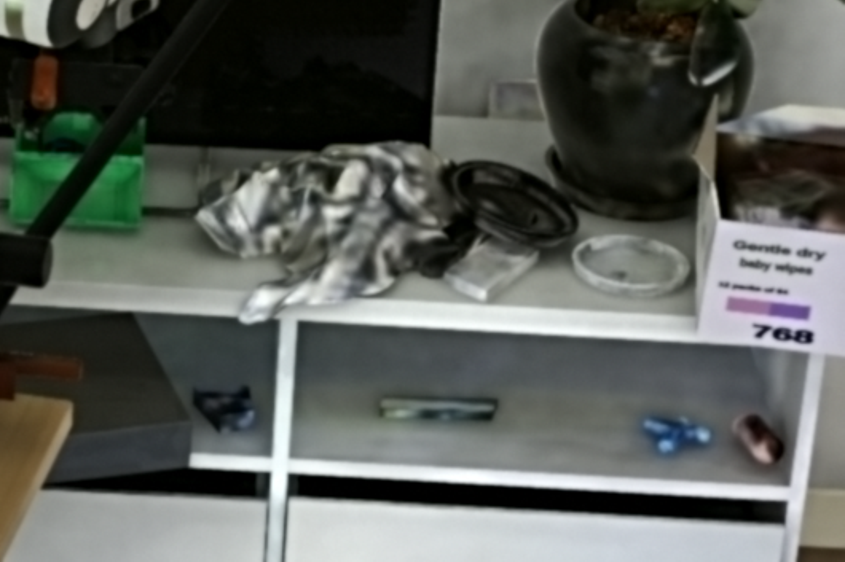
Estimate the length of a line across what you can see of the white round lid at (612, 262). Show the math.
Actual size ~ 11.9 cm
Endpoints: (572, 258), (688, 272)
Apparent size = sqrt((688 - 572)**2 + (272 - 258)**2) = 117 px
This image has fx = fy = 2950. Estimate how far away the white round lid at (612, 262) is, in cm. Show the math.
Distance from the camera = focal length * actual size / apparent size = 2950 * 11.9 / 117 = 300.0 cm
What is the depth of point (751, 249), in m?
2.862
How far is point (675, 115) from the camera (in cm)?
306.4
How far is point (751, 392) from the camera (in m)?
3.212
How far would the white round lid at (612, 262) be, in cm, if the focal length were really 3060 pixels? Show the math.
Distance from the camera = focal length * actual size / apparent size = 3060 * 11.9 / 117 = 311.2 cm
